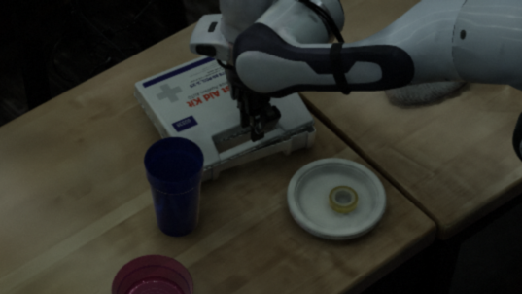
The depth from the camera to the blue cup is 5.6 ft.
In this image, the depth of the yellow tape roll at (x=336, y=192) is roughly 6.0 ft.
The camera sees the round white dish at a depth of 6.0 ft.
